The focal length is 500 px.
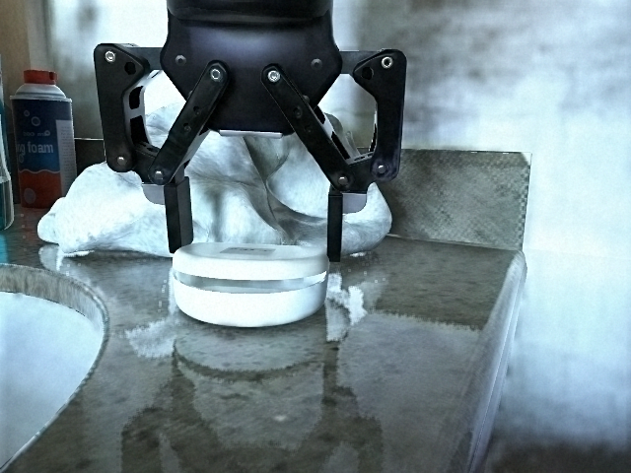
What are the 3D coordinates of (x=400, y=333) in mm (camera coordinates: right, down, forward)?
(39, 45, 231)

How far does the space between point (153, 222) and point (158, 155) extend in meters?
0.102

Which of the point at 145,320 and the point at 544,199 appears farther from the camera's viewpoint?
the point at 544,199

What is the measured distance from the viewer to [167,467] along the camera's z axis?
13.5 cm

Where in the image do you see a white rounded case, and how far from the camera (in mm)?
[233, 269], 222 mm

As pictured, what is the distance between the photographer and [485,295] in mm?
290

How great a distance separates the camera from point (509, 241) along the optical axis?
1.379ft

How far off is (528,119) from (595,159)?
58 millimetres

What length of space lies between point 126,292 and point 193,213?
2.51 inches

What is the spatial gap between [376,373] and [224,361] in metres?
0.060

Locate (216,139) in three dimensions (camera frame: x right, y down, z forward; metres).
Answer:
(-0.073, -0.071, 0.370)

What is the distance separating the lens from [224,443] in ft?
0.479

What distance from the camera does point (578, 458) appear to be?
0.425 meters

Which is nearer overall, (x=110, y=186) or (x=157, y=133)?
(x=110, y=186)

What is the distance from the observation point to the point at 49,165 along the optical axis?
55.1cm

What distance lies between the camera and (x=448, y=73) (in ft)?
1.384

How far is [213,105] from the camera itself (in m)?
0.227

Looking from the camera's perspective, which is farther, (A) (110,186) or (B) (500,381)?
(A) (110,186)

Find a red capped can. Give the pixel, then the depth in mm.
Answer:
[37,135], 541 mm
